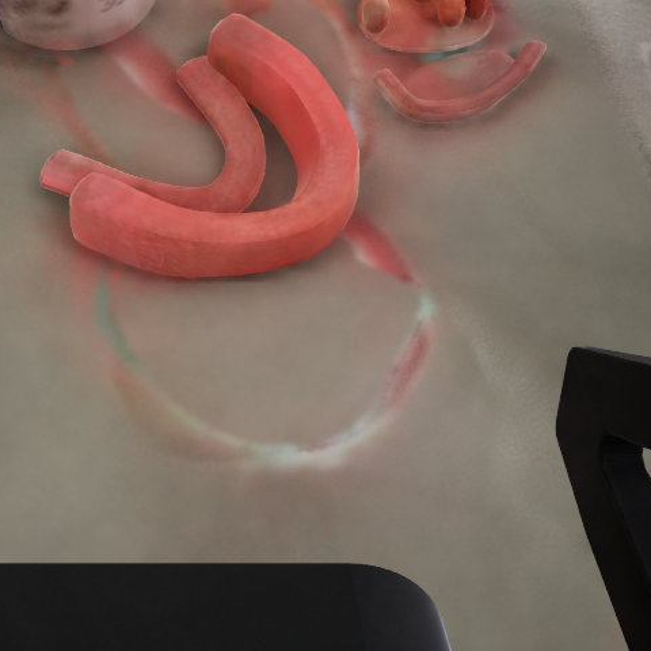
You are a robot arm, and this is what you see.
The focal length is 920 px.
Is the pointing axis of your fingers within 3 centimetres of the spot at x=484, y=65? No.
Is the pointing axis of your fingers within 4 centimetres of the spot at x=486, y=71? No.
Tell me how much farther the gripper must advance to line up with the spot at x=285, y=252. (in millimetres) The spot at x=285, y=252 is 76 millimetres ahead.
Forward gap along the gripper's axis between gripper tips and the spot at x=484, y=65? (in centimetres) Close to 12.6 centimetres.
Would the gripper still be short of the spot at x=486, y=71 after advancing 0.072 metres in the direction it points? Yes.
